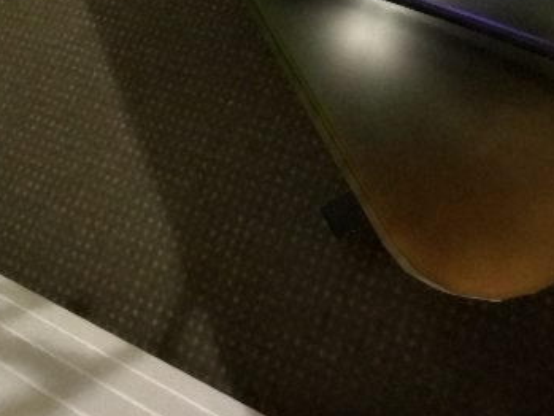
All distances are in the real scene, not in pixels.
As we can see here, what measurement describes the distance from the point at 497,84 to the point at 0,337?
0.676m

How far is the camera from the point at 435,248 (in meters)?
0.086

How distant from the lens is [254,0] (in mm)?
100

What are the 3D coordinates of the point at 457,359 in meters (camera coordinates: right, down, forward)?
(0.330, 0.266, 0.754)

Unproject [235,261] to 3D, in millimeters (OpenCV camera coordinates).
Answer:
(-97, 103, 828)

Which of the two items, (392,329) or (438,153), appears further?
(392,329)

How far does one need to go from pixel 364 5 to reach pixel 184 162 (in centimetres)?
81.6

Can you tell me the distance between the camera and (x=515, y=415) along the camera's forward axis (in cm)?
73.5

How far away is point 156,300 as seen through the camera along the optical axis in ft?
2.768

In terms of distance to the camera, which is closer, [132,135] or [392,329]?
[392,329]

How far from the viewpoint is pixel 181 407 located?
0.570 m

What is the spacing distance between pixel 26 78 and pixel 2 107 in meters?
0.104

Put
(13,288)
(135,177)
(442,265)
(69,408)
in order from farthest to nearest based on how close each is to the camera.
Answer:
(135,177) > (13,288) > (69,408) > (442,265)

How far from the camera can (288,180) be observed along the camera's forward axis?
83.0 cm

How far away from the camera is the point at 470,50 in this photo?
0.089 metres

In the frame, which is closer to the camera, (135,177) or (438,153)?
(438,153)

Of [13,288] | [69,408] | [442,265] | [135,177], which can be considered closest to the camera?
[442,265]

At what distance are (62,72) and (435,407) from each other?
1.172 metres

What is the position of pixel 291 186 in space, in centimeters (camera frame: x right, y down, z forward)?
(2.6, -6.0, 82.7)

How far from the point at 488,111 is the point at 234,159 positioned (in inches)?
30.98

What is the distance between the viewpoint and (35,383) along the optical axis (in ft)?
1.580

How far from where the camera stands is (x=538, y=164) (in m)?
0.085

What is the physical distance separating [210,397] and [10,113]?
913mm
